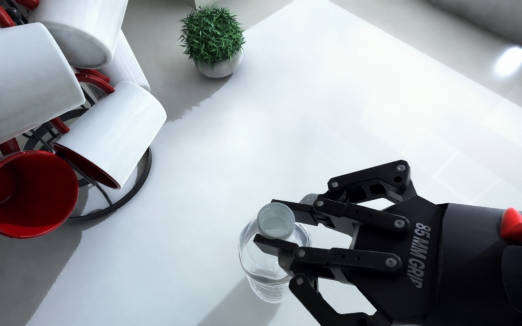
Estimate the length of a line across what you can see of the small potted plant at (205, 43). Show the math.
Physical span ≈ 11.2 cm
Edges: (185, 53), (239, 27)
Apparent span = √((239 - 185)² + (53 - 27)²) = 60 px
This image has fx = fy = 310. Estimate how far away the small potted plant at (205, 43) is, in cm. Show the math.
Depth = focal length × physical span / apparent span = 310 × 11.2 / 60 = 57.9 cm
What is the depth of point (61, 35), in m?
0.286
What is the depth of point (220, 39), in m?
0.546
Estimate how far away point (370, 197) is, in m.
0.242
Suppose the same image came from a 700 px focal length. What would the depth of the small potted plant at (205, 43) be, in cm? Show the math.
Depth = focal length × physical span / apparent span = 700 × 11.2 / 60 = 130.7 cm
